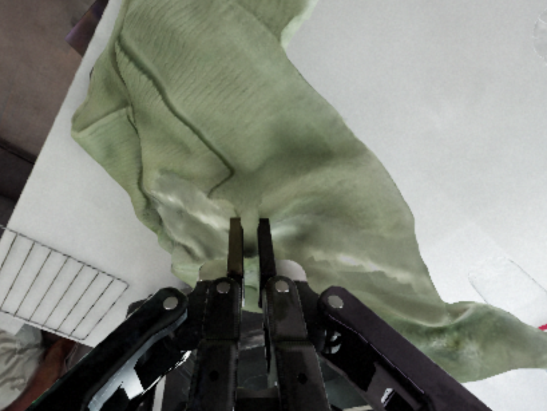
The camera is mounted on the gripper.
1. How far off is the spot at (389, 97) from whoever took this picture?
11.0 inches
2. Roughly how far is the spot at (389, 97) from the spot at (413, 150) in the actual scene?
2.9 inches
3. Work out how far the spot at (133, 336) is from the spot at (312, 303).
2.4 inches
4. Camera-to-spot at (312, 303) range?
4.3 inches
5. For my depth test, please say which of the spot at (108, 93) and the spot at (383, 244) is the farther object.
the spot at (108, 93)
